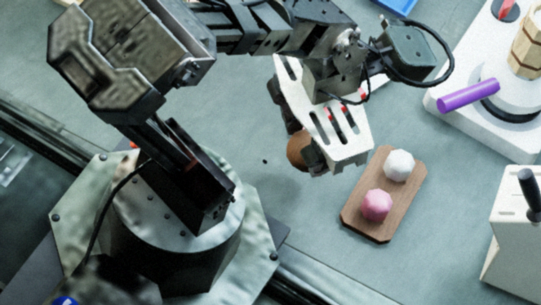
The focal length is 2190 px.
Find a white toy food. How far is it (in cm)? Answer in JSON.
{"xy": [400, 172], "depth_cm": 215.8}
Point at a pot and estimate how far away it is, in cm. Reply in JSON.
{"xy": [493, 80], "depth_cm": 219.9}
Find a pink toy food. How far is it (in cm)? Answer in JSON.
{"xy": [376, 199], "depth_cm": 212.8}
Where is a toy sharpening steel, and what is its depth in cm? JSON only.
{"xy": [529, 181], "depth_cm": 200.4}
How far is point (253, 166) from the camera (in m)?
2.157
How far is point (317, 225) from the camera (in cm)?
213.6
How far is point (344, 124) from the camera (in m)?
2.012
